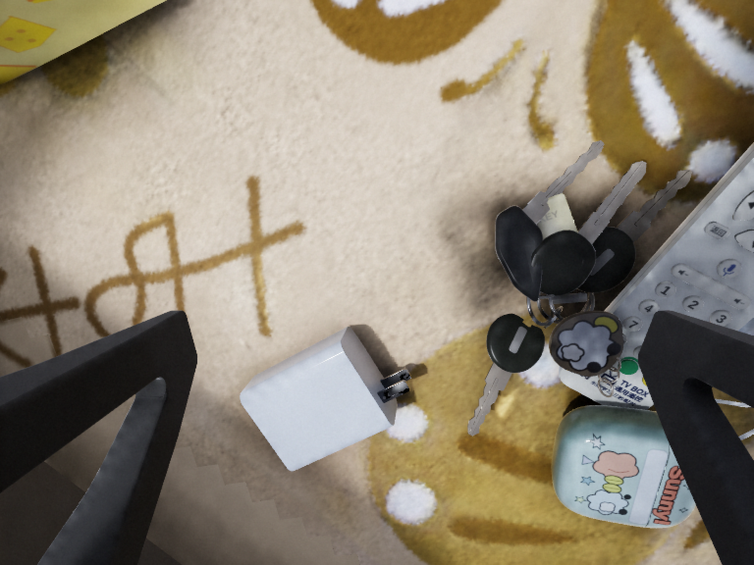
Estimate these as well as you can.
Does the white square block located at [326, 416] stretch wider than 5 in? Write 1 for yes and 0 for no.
0
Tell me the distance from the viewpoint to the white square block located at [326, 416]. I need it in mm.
It's roughly 224 mm from the lens.
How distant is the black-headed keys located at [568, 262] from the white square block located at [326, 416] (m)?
0.135 m or so.
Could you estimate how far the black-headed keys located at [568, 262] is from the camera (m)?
Its depth is about 0.203 m.
